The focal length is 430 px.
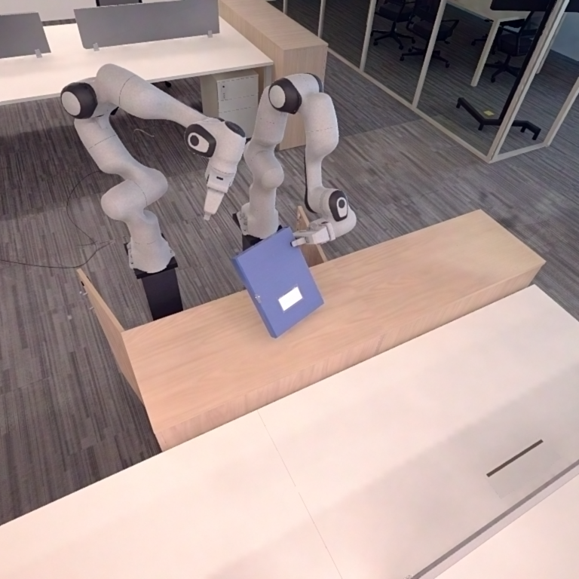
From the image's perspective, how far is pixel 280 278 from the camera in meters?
1.49

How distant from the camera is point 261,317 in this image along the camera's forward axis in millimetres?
1488

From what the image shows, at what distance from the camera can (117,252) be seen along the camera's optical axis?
10.122 ft

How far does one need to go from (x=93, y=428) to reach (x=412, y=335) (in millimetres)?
1668

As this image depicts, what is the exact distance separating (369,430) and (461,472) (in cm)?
32.6

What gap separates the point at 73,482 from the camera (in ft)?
6.71

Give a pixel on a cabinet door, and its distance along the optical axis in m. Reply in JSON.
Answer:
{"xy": [115, 331], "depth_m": 1.679}

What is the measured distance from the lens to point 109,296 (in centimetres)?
281.0

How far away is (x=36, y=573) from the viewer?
119.3cm

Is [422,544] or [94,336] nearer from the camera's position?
[422,544]

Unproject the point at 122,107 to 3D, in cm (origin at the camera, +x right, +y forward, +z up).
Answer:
(-50.7, 130.8, 55.3)

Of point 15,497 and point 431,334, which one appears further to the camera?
point 15,497

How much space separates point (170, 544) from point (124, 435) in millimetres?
1075

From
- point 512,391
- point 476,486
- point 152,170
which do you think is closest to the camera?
point 476,486

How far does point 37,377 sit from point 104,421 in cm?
50.0

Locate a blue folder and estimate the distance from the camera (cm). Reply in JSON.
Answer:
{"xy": [286, 303], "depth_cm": 150.5}

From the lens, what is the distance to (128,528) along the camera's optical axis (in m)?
1.28

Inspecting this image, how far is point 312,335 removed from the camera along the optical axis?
159.9 centimetres

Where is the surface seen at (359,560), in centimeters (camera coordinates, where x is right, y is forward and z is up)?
(20.6, 125.9, -79.2)
